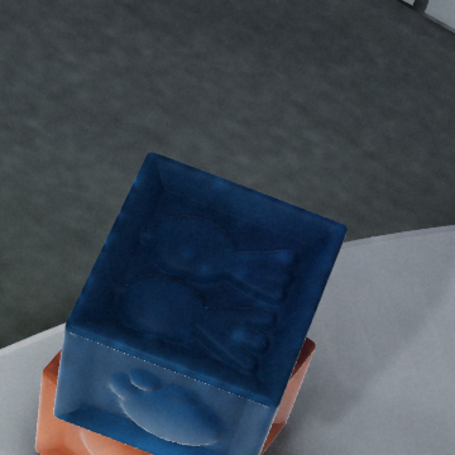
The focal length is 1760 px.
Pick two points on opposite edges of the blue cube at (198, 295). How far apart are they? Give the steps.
Physical size: about 7.5 cm
Edges: (139, 449), (242, 185)
Apparent size = sqrt((242 - 139)^2 + (449 - 185)^2) = 283 px
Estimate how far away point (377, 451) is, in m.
0.532
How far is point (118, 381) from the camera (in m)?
0.434
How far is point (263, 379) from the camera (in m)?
0.419
